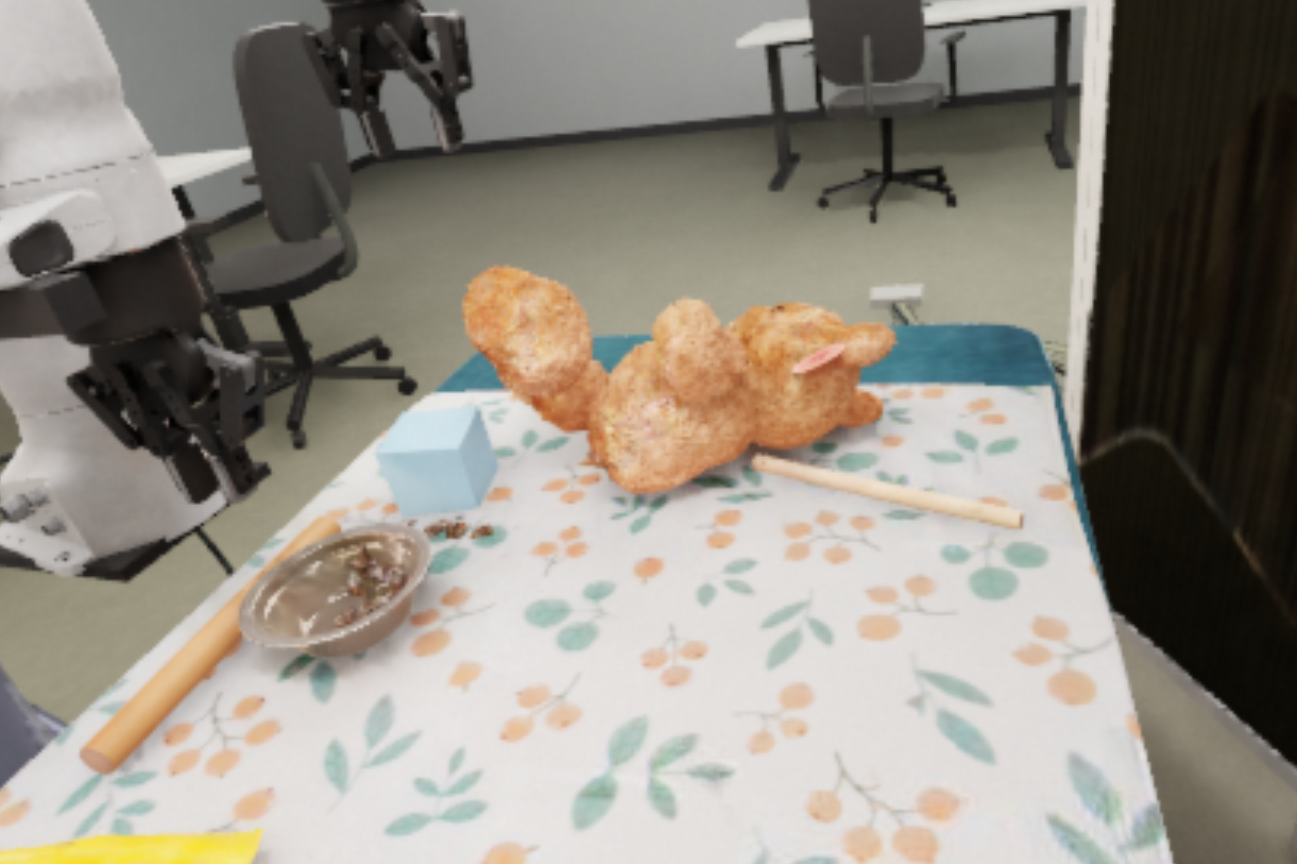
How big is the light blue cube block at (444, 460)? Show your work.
Actual size ≈ 9.9 cm
Opposite edges: (379, 467), (493, 455)
Size in pixels = √((493 - 379)² + (467 - 455)²) = 115 px
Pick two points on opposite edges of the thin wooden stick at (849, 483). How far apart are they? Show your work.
Actual size ≈ 23.4 cm
Opposite edges: (752, 462), (1022, 521)
Size in pixels = √((1022 - 752)² + (521 - 462)²) = 276 px
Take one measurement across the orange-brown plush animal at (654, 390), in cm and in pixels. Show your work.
Actual size ≈ 34.0 cm
Opposite edges: (497, 371), (876, 417)
Size in pixels = √((876 - 497)² + (417 - 371)²) = 382 px
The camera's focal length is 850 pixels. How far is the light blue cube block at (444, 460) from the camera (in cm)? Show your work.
Distance from the camera = focal length × actual size / size in pixels = 850 × 9.9 / 115 = 73.2 cm
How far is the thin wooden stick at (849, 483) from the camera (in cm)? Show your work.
Distance from the camera = focal length × actual size / size in pixels = 850 × 23.4 / 276 = 72.1 cm
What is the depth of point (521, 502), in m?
0.77
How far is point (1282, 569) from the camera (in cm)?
103.1
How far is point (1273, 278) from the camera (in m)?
0.94
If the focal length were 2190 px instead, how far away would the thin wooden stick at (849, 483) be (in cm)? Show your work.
Distance from the camera = focal length × actual size / size in pixels = 2190 × 23.4 / 276 = 185.7 cm
